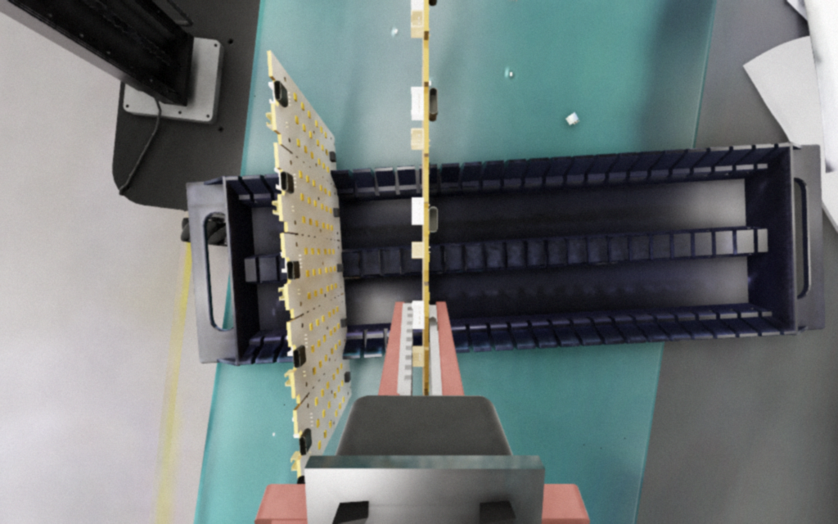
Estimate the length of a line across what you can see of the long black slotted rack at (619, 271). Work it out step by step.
Real size ≈ 13.7 cm
Edges: (621, 153), (631, 343)
Apparent size = √((631 - 621)² + (343 - 153)²) = 190 px
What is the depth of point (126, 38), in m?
0.568
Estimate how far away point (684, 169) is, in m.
0.249
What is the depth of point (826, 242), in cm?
27.7
